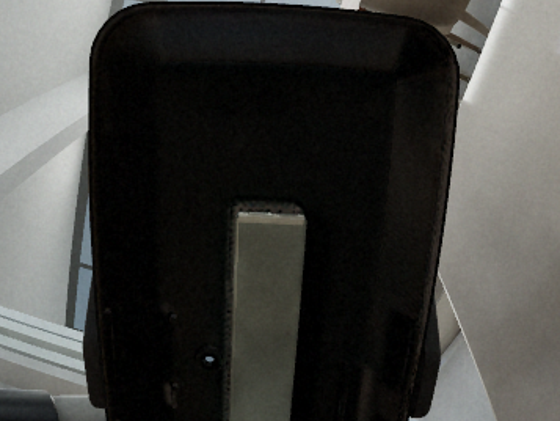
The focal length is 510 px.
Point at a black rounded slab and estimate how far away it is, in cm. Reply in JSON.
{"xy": [314, 168], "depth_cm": 8.5}
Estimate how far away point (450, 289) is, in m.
0.33
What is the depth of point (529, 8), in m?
0.29
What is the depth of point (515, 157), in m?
0.28
